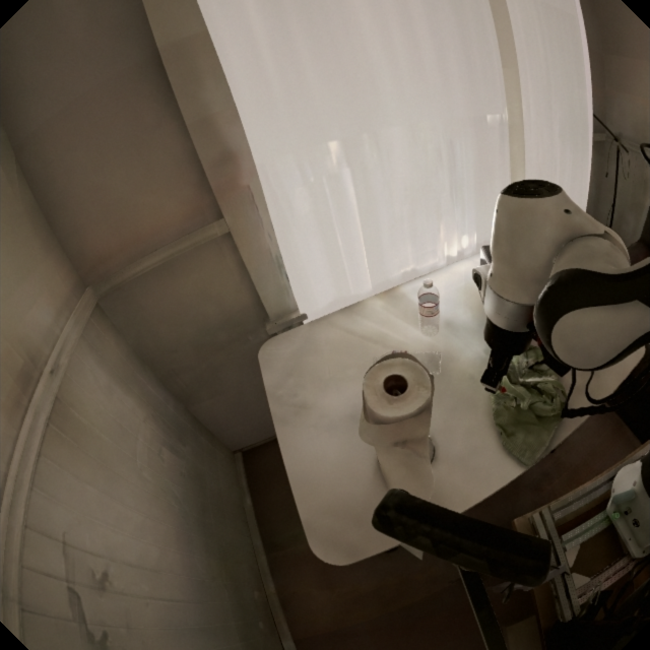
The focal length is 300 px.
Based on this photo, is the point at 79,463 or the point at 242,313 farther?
the point at 242,313

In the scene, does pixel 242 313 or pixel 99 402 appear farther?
pixel 242 313

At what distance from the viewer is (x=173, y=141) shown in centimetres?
67.5

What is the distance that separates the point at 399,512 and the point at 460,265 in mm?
1105

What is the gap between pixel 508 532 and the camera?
18.4cm

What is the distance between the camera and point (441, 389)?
75.9 cm

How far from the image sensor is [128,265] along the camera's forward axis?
0.82 metres

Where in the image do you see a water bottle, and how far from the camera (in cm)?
(426, 310), 83.0 cm

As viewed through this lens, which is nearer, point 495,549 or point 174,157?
point 495,549

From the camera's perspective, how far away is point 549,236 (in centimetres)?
23.6

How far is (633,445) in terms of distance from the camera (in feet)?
2.97

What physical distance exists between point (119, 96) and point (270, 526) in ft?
5.83

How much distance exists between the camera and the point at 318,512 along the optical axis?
1.968ft

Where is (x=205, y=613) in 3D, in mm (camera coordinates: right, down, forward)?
(-367, 888, 575)

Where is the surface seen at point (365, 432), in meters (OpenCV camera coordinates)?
(0.067, 0.180, 0.485)

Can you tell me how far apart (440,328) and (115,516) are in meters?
1.09

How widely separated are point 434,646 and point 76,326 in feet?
5.62

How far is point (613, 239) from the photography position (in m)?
0.20

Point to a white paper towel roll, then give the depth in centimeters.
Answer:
(388, 434), 46.1 centimeters
